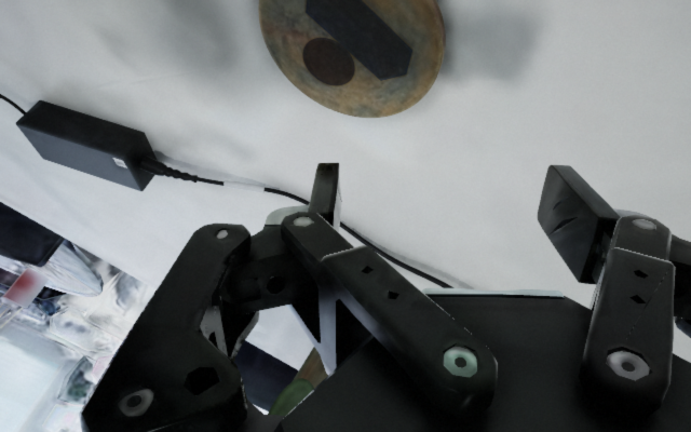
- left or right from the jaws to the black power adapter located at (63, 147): Left
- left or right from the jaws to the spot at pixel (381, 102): Left
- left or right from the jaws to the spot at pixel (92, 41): Left
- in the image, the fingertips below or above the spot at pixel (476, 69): Below
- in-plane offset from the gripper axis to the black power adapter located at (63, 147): 278 mm left and 75 mm down
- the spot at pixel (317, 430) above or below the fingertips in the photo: Below
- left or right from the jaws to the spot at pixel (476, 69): Right
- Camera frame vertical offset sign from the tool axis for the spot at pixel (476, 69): Up
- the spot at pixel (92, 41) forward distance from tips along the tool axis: 185 mm
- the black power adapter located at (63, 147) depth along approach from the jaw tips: 218 mm
